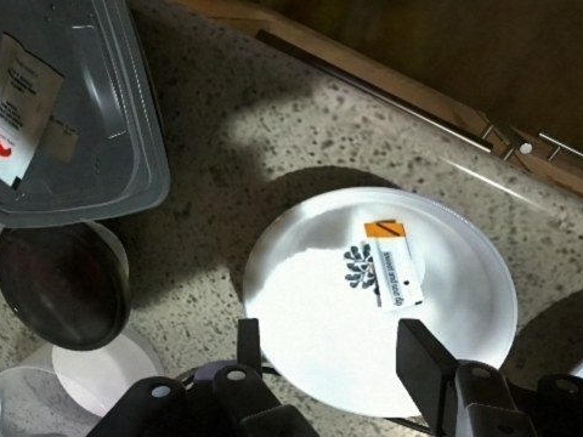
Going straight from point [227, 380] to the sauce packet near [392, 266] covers 205 millimeters.
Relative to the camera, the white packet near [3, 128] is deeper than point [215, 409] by 143 millimeters.
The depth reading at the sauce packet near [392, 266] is 302 millimeters.
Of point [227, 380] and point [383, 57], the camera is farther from point [383, 57].
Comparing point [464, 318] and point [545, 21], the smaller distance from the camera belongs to point [464, 318].
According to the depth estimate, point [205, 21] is 290 millimeters from the camera.
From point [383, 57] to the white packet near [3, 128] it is 954 millimeters.
